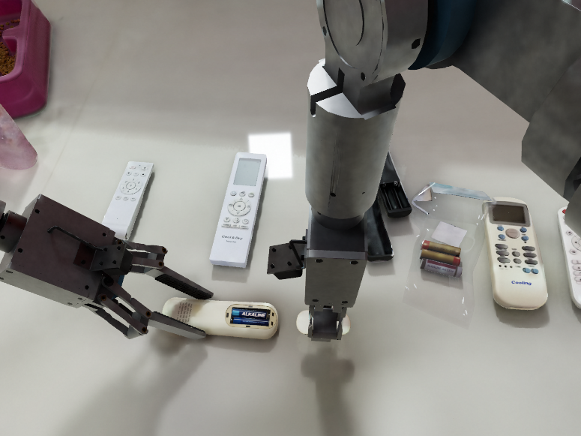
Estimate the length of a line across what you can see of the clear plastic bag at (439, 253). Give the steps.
Physical span ≈ 8.0 cm
Endpoints: (413, 249), (477, 260)
Span in pixels = √((477 − 413)² + (260 − 249)²) = 65 px
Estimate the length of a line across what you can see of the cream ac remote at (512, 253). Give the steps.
Physical span ≈ 6.1 cm
Endpoints: (488, 257), (539, 249)
Span in pixels = √((539 − 488)² + (257 − 249)²) = 52 px
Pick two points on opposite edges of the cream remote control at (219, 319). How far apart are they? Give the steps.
Physical span ≈ 4.3 cm
Endpoints: (218, 335), (221, 300)
Span in pixels = √((221 − 218)² + (335 − 300)²) = 35 px
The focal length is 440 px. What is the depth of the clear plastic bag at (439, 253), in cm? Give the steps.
Distance from the camera = focal length × physical span ÷ span in pixels = 440 × 8.0 ÷ 65 = 54.2 cm
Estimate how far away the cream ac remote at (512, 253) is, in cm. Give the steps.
Distance from the camera = focal length × physical span ÷ span in pixels = 440 × 6.1 ÷ 52 = 51.6 cm
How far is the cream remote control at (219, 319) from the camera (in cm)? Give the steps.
Distance from the camera = focal length × physical span ÷ span in pixels = 440 × 4.3 ÷ 35 = 54.1 cm
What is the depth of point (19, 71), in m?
0.71
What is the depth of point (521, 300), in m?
0.52
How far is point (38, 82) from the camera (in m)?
0.76
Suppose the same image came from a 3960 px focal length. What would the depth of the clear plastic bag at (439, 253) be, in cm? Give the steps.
Distance from the camera = focal length × physical span ÷ span in pixels = 3960 × 8.0 ÷ 65 = 487.4 cm
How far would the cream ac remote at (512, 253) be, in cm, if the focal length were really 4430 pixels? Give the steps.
Distance from the camera = focal length × physical span ÷ span in pixels = 4430 × 6.1 ÷ 52 = 519.7 cm
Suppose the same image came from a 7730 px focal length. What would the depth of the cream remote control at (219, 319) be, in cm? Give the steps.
Distance from the camera = focal length × physical span ÷ span in pixels = 7730 × 4.3 ÷ 35 = 949.7 cm
